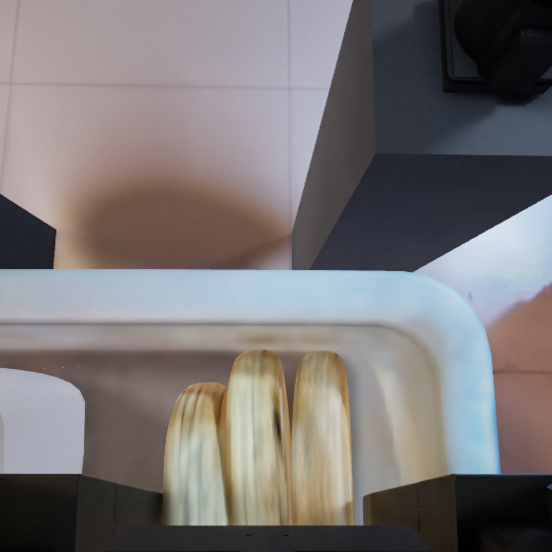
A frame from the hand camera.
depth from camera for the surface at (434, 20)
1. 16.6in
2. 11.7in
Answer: 2
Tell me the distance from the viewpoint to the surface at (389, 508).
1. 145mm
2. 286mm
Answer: 1
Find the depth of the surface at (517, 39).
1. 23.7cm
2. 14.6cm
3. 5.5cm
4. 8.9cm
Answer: 1
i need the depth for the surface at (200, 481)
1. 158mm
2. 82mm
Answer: 1
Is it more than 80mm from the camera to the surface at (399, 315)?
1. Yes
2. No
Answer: 1
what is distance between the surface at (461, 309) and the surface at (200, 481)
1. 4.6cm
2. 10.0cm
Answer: 2
